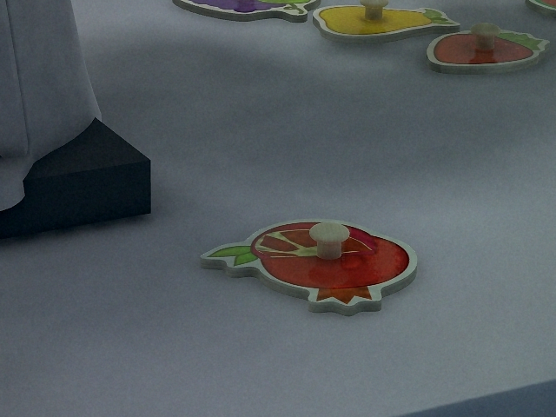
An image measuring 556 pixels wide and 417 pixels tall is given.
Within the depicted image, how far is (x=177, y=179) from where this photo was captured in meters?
0.74

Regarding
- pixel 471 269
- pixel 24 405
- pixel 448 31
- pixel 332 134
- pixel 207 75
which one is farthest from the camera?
pixel 448 31

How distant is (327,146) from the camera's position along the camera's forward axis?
774 millimetres

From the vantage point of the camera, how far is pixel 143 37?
2.945 feet

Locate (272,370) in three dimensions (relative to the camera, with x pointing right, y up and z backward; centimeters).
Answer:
(-0.2, -4.7, -59.8)

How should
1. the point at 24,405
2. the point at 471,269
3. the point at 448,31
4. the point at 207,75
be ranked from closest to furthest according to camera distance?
1. the point at 24,405
2. the point at 471,269
3. the point at 207,75
4. the point at 448,31

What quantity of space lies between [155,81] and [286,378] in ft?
0.90

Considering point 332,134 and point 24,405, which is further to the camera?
point 332,134

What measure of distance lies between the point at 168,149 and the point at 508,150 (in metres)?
0.13

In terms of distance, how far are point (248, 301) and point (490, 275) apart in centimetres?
8.1

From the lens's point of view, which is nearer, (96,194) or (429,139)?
(96,194)

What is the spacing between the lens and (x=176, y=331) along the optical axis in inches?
24.47

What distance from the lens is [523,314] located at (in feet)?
2.09

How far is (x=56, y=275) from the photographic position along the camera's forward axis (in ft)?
2.16

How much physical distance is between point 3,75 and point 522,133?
0.22 metres

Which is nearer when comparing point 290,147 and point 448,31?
point 290,147

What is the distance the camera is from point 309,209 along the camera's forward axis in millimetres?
715

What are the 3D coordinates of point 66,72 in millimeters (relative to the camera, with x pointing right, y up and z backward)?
(-73, 47, -714)

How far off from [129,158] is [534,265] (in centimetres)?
14.1

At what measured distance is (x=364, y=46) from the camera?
89.2 centimetres

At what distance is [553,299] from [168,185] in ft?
0.51

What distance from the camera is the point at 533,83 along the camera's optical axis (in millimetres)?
849

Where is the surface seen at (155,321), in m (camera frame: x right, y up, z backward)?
(-0.037, -0.034, -0.628)
